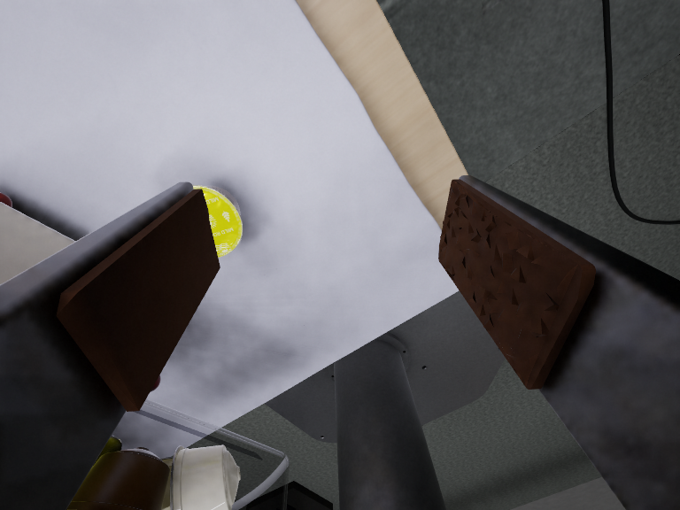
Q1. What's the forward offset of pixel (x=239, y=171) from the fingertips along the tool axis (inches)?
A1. about 5.8 inches

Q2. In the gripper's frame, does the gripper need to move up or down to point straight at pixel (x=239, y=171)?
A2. down

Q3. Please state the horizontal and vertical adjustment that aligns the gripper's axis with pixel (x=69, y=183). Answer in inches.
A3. 7.3 inches left, 1.0 inches down

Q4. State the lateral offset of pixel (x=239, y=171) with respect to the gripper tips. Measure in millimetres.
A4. 63 millimetres left

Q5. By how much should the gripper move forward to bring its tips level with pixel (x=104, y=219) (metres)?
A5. about 0.146 metres

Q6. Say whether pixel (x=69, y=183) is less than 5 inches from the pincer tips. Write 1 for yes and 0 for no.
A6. 0

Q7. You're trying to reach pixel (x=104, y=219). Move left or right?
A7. left

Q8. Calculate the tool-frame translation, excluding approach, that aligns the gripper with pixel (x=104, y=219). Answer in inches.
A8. 6.7 inches left, 2.1 inches down

